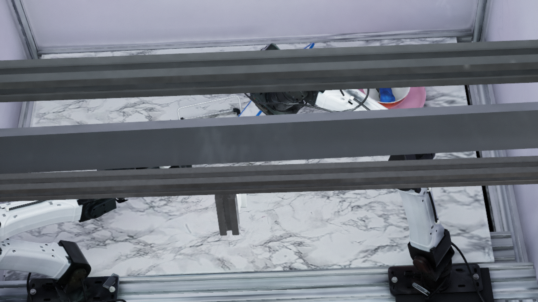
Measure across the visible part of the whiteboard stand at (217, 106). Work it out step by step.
Real size ≈ 15.4 cm
Edge pixels: (177, 109), (241, 105)
Apparent size = sqrt((241 - 177)^2 + (109 - 105)^2) = 64 px
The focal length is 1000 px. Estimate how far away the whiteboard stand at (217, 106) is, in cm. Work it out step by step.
Depth = focal length * real size / apparent size = 1000 * 15.4 / 64 = 240.6 cm
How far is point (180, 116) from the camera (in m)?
2.524
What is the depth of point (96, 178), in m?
1.436
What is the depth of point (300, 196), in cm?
235.1
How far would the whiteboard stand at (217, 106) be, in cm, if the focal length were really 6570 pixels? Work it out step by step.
Depth = focal length * real size / apparent size = 6570 * 15.4 / 64 = 1580.9 cm
